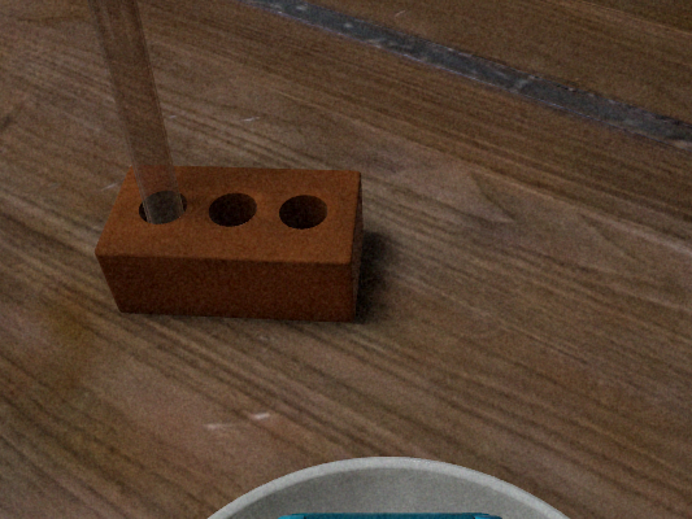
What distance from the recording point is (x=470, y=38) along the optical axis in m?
0.452

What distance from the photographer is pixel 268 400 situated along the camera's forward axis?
29.0cm

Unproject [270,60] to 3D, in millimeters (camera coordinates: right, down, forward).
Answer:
(-44, -117, 444)

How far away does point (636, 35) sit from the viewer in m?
0.446

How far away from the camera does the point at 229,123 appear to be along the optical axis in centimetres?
40.5

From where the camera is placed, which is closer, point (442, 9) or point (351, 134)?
point (351, 134)

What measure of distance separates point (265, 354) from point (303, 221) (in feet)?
0.193

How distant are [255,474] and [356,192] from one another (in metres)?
0.117

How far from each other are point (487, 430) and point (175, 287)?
0.134m

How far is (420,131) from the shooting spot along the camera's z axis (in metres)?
0.395

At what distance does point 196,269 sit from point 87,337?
0.059 meters

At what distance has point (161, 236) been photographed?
297 mm

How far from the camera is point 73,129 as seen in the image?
40.8 cm

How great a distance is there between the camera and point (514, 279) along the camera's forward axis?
1.065ft

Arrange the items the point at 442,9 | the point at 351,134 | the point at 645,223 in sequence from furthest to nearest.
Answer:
the point at 442,9 > the point at 351,134 > the point at 645,223

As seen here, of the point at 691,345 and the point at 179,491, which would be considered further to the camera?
the point at 691,345

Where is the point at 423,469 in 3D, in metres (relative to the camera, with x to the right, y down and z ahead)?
(0.021, 0.055, 0.199)
